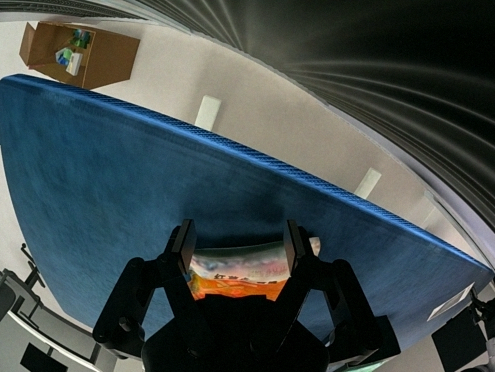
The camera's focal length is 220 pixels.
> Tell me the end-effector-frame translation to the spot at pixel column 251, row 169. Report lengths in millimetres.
9 right, 43 up, 12 forward
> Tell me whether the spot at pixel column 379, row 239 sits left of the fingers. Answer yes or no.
no
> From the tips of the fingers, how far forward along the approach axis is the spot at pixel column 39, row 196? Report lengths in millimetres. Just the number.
16
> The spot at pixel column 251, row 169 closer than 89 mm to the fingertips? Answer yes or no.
yes
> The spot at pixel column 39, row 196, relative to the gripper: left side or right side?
left
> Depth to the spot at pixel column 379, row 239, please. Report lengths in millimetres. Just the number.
185
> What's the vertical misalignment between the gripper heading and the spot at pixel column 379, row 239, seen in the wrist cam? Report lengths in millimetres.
30 down
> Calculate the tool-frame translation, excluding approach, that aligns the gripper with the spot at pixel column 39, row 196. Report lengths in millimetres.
238 left, 14 up
